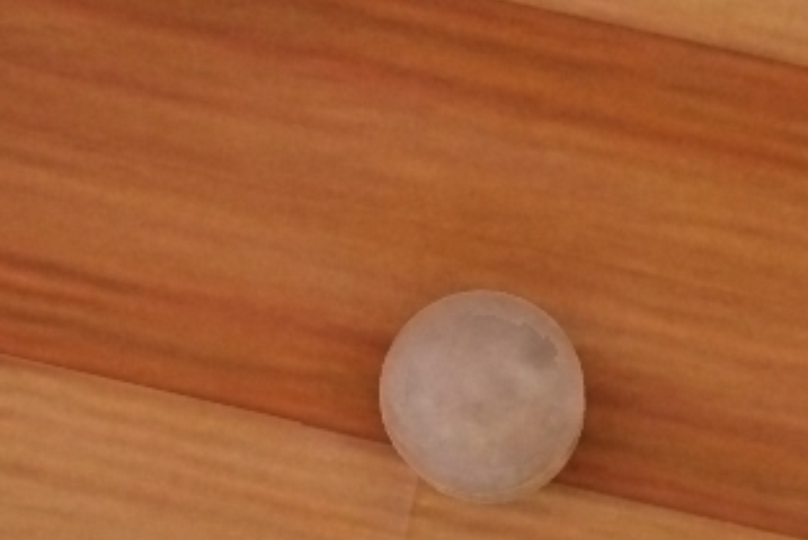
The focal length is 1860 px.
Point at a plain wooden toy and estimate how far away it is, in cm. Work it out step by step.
Location: (471, 406)
Edges: (380, 396), (582, 396)
Apparent size = 582 - 380 = 202 px
Actual size ≈ 2.0 cm
Distance from the camera = focal length * actual size / apparent size = 1860 * 2.0 / 202 = 18.4 cm
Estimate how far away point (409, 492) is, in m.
0.237
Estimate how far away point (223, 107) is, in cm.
23.9
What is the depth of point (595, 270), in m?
0.237
